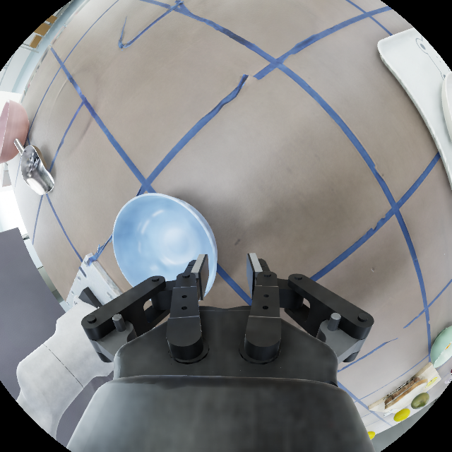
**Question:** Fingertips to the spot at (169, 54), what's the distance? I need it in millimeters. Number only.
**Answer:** 300

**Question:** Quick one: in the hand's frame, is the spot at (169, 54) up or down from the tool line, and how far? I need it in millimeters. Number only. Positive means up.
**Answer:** +270

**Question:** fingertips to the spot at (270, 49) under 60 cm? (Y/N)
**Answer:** Y

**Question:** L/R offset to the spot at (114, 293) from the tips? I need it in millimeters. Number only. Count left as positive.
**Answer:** +206

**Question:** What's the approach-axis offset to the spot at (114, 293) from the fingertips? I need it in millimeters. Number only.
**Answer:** 107

